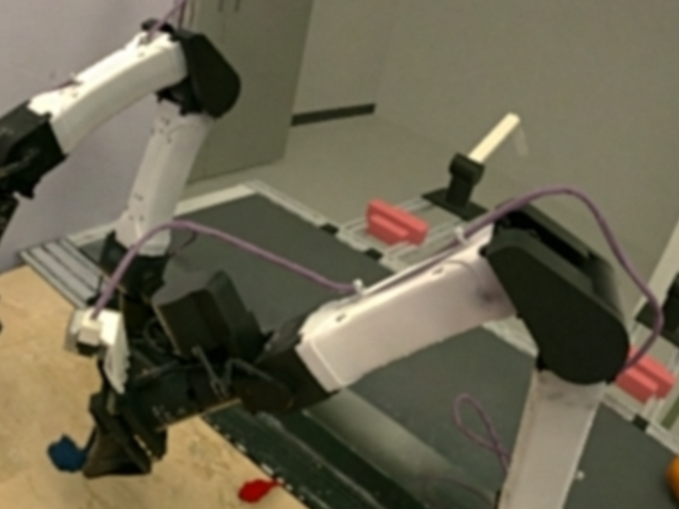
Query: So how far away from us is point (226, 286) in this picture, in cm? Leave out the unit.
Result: 54.6
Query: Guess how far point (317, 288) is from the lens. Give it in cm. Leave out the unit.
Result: 110.0
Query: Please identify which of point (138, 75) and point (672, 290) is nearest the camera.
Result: point (138, 75)
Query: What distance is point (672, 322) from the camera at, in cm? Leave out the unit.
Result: 128.0
